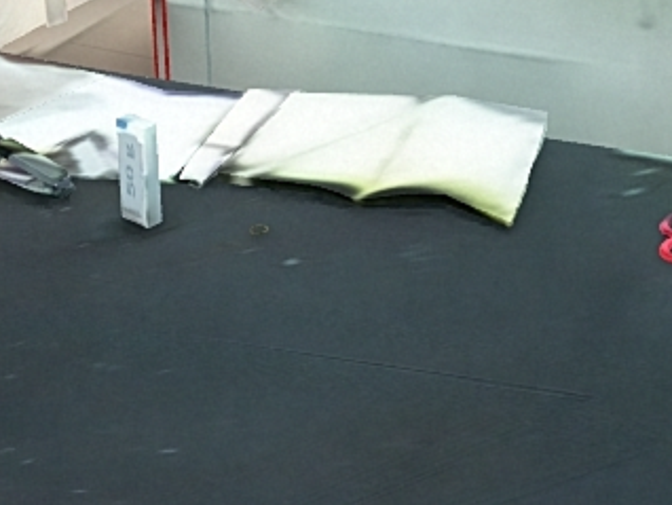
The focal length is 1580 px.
Estimate how far from the lens the spot at x=15, y=96 is. (Unit: feet) Round it. Don't use digits.
Seven feet.
How far would I have to move to get from the spot at x=419, y=132 to the spot at x=191, y=140 in a straight line? (Unit: feet) Round it. Don't use digits.
One foot.
Give the depth of the spot at x=191, y=140 relative to the camera. (Unit: feet) Round it. Don't use digits.
Six feet.
Give the depth of the spot at x=419, y=132 relative to the camera. (Unit: feet) Round it. Don't use digits.
Six feet.
I want to know how far the spot at x=493, y=117 is from the camera. (Unit: feet) Round it. Don't use digits.
Six feet.
How distant is the spot at x=15, y=96 from the spot at x=56, y=180? (Unit: feet) Round it. Don't use digits.
One foot.
